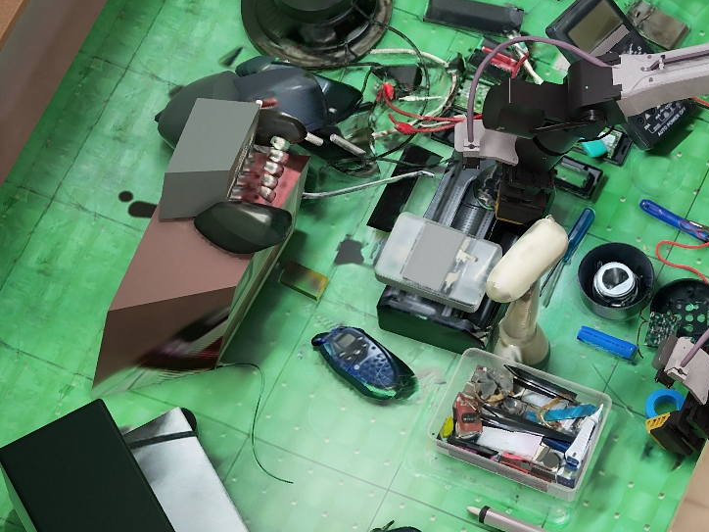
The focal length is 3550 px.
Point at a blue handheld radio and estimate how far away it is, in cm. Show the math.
Position in the image: (388, 377)
Edge pixels: (326, 332), (409, 399)
Apparent span = sqrt((409 - 326)^2 + (399 - 332)^2) = 107 px
Real span ≈ 14.0 cm
Distance from the camera = focal length * real span / apparent span = 3550 * 14.0 / 107 = 464.5 cm
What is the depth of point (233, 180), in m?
4.393
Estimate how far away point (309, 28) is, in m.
4.657
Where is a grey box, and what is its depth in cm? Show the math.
Position in the image: (224, 144)
Edge pixels: (219, 247), (245, 102)
Apparent span = sqrt((245 - 219)^2 + (247 - 102)^2) = 147 px
Real span ≈ 18.7 cm
Distance from the camera = focal length * real span / apparent span = 3550 * 18.7 / 147 = 451.6 cm
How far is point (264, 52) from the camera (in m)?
4.678
